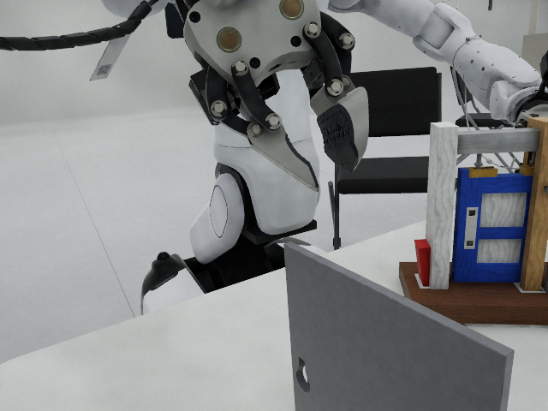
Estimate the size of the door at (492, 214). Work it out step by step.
Physical size ≈ 14.1 cm
Edge pixels: (488, 282), (496, 167)
Size in the image = sqrt((496 - 488)^2 + (282 - 167)^2) = 115 px
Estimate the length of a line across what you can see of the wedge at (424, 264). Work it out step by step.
Physical size ≈ 5.9 cm
Edge pixels: (421, 238), (427, 286)
Size in the image = sqrt((427 - 421)^2 + (286 - 238)^2) = 48 px
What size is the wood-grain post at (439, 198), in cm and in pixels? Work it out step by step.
Physical size ≈ 19.8 cm
Edge pixels: (434, 289), (444, 121)
Size in the image = sqrt((444 - 434)^2 + (289 - 121)^2) = 168 px
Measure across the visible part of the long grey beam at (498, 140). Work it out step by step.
Physical size ≈ 2.6 cm
Edge pixels: (498, 129), (499, 153)
Size in the image = sqrt((499 - 498)^2 + (153 - 129)^2) = 24 px
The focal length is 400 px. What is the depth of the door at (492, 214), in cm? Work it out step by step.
Depth = focal length * physical size / size in the image = 400 * 14.1 / 115 = 49.0 cm
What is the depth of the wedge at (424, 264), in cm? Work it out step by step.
Depth = focal length * physical size / size in the image = 400 * 5.9 / 48 = 49.2 cm
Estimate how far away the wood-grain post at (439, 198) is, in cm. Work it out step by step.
Depth = focal length * physical size / size in the image = 400 * 19.8 / 168 = 47.1 cm
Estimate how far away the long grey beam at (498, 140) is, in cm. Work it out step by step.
Depth = focal length * physical size / size in the image = 400 * 2.6 / 24 = 43.3 cm
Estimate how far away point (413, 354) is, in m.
0.155
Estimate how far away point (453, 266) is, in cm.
49.8
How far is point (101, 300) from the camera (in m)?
1.816
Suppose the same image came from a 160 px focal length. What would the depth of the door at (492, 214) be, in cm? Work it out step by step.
Depth = focal length * physical size / size in the image = 160 * 14.1 / 115 = 19.6 cm
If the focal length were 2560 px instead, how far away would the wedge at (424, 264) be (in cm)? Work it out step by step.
Depth = focal length * physical size / size in the image = 2560 * 5.9 / 48 = 314.7 cm
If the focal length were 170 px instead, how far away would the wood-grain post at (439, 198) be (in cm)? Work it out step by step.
Depth = focal length * physical size / size in the image = 170 * 19.8 / 168 = 20.0 cm
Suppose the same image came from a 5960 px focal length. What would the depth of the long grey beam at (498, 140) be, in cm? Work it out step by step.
Depth = focal length * physical size / size in the image = 5960 * 2.6 / 24 = 645.7 cm
